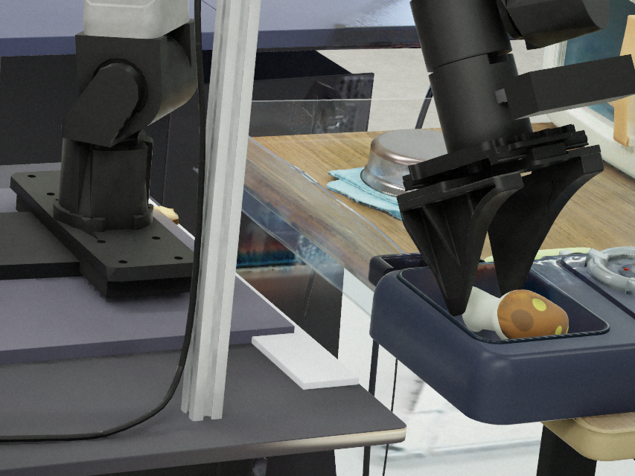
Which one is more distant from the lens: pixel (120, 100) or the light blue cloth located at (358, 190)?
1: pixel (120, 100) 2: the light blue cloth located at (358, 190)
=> 2: the light blue cloth located at (358, 190)
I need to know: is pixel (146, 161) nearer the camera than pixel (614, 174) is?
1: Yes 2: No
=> 1: Yes
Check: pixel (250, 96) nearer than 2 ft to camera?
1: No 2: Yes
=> 1: No
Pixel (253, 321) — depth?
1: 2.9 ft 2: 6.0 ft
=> 2: 6.0 ft
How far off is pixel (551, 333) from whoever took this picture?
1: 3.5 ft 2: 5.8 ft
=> 2: 5.8 ft
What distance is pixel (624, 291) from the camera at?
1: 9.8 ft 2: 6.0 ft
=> 2: 6.0 ft
